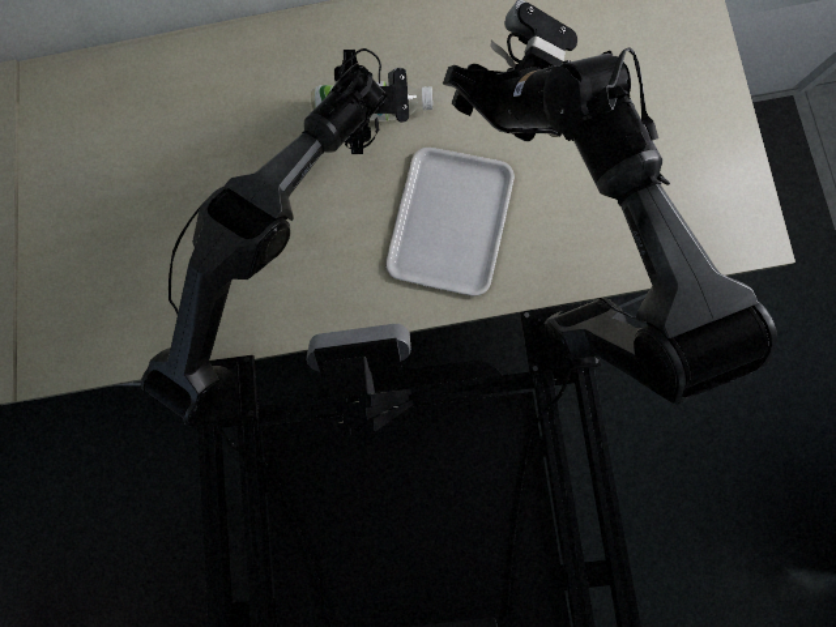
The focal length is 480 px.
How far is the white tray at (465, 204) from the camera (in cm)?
92.1
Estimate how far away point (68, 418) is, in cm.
164.5
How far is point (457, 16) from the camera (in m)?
0.966
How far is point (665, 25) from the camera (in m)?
0.941
